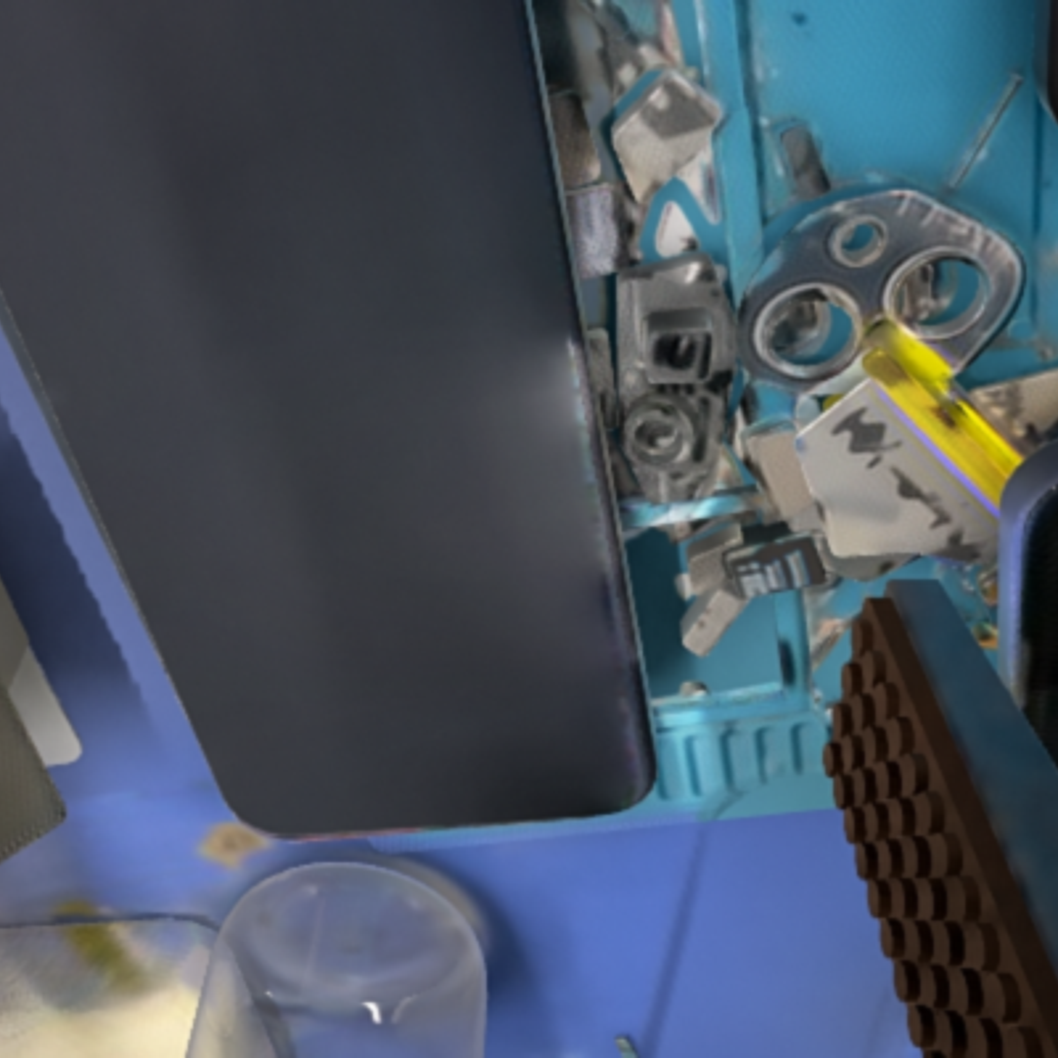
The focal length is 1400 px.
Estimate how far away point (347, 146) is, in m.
0.163
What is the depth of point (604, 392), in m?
0.207
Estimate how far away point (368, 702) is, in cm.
21.8
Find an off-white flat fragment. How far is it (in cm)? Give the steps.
Position in the image: (950, 509)
Edges: (833, 552), (959, 426)
Size in pixels = √((959 - 833)² + (552 - 426)²) = 178 px
Physical size ≈ 2.6 cm
Depth = focal length · physical size / size in pixels = 1400 · 2.6 / 178 = 20.4 cm
